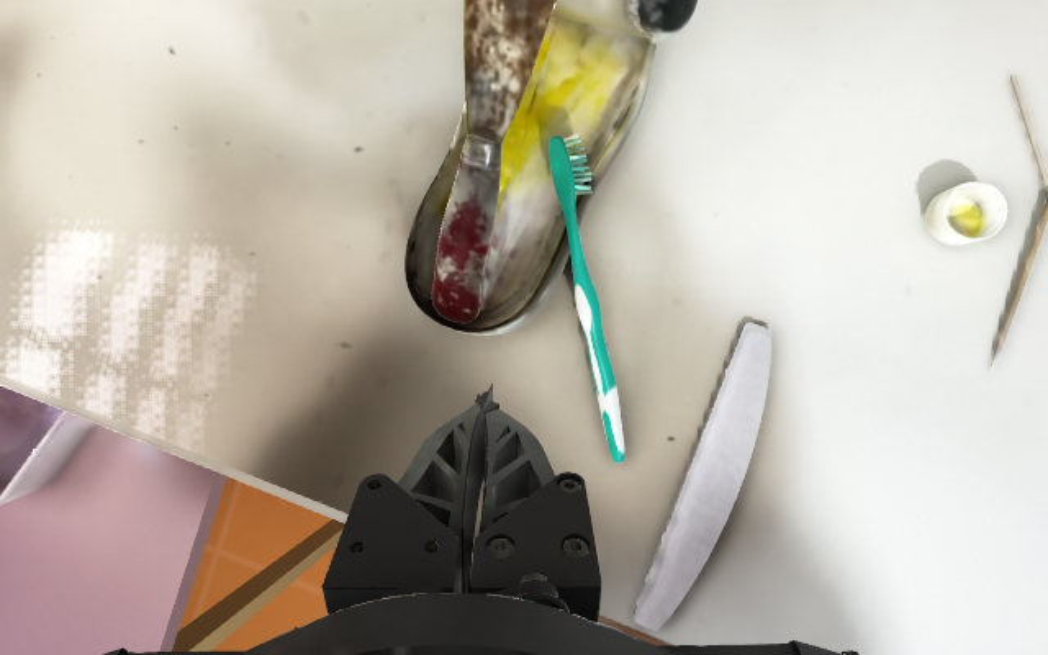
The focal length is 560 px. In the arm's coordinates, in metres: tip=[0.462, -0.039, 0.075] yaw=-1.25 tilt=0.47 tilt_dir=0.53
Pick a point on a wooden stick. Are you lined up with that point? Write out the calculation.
Wooden stick: pixel (1038, 238)
Spot straight below the gripper: (530, 376)
Offset right in the image ≈ 0.273 m
Offset up in the image ≈ 0.075 m
Image right, in the arm's axes = (cos(yaw), sin(yaw)) = (cos(-1.25), sin(-1.25)) = (0.315, -0.949)
Image up, in the arm's axes = (-sin(yaw), cos(yaw)) = (0.949, 0.315)
Move = offset right × image right + offset up × image up = 0.273 × (0.315, -0.949) + 0.075 × (0.949, 0.315) = (0.157, -0.235) m
New position = tip + move = (0.462, -0.039) + (0.157, -0.235) = (0.619, -0.274) m
Length of the move = √(0.157² + (-0.235)²) = 0.283 m
Lined up (within 0.02 m)? 0.283 ≥ 0.02, so no
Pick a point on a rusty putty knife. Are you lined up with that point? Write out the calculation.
Rusty putty knife: pixel (490, 103)
Spot straight below the gripper: (530, 376)
Offset right in the image ≈ -0.007 m
Offset up in the image ≈ 0.121 m
Image right, in the arm's axes = (cos(yaw), sin(yaw)) = (cos(-1.25), sin(-1.25)) = (0.315, -0.949)
Image up, in the arm's axes = (-sin(yaw), cos(yaw)) = (0.949, 0.315)
Move = offset right × image right + offset up × image up = -0.007 × (0.315, -0.949) + 0.121 × (0.949, 0.315) = (0.113, 0.045) m
New position = tip + move = (0.462, -0.039) + (0.113, 0.045) = (0.575, 0.006) m
Length of the move = √(0.113² + 0.045²) = 0.122 m
Lined up (within 0.02 m)? 0.122 ≥ 0.02, so no
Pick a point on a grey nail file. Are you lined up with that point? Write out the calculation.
Grey nail file: pixel (745, 369)
Spot straight below the gripper: (530, 376)
Offset right in the image ≈ 0.123 m
Offset up in the image ≈ 0.005 m
Image right, in the arm's axes = (cos(yaw), sin(yaw)) = (cos(-1.25), sin(-1.25)) = (0.315, -0.949)
Image up, in the arm's axes = (-sin(yaw), cos(yaw)) = (0.949, 0.315)
Move = offset right × image right + offset up × image up = 0.123 × (0.315, -0.949) + 0.005 × (0.949, 0.315) = (0.043, -0.115) m
New position = tip + move = (0.462, -0.039) + (0.043, -0.115) = (0.505, -0.154) m
Length of the move = √(0.043² + (-0.115)²) = 0.123 m
Lined up (within 0.02 m)? 0.123 ≥ 0.02, so no
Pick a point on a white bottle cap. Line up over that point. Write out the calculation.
White bottle cap: pixel (973, 212)
Spot straight below the gripper: (530, 376)
Offset right in the image ≈ 0.244 m
Offset up in the image ≈ 0.091 m
Image right, in the arm's axes = (cos(yaw), sin(yaw)) = (cos(-1.25), sin(-1.25)) = (0.315, -0.949)
Image up, in the arm's axes = (-sin(yaw), cos(yaw)) = (0.949, 0.315)
Move = offset right × image right + offset up × image up = 0.244 × (0.315, -0.949) + 0.091 × (0.949, 0.315) = (0.163, -0.203) m
New position = tip + move = (0.462, -0.039) + (0.163, -0.203) = (0.625, -0.242) m
Length of the move = √(0.163² + (-0.203)²) = 0.260 m
Lined up already (within 0.02 m)? 0.260 ≥ 0.02, so no
